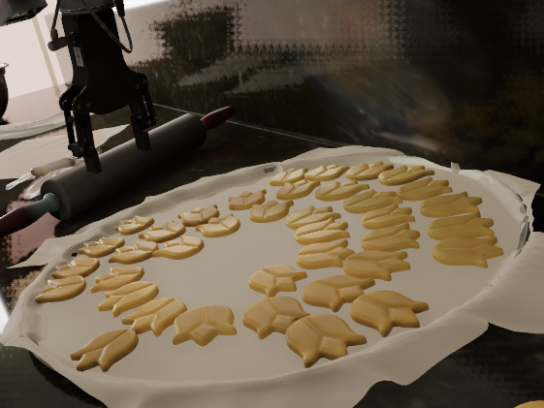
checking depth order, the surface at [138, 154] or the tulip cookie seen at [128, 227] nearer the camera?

the tulip cookie seen at [128, 227]

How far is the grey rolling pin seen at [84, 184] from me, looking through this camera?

753 millimetres or so.

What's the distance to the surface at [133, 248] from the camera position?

The camera is 602 millimetres from the surface at [133, 248].

